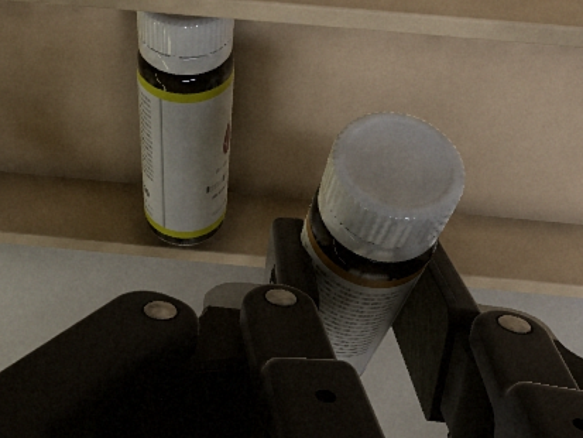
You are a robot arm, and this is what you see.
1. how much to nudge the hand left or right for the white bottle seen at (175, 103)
38 millimetres to the left, roughly.
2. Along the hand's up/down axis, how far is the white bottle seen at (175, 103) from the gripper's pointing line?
Around 29 millimetres up, I think.
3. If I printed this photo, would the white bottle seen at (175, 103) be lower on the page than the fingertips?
No.
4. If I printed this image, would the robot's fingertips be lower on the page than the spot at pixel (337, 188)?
Yes.
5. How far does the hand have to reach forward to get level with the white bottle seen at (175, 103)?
Roughly 25 millimetres.
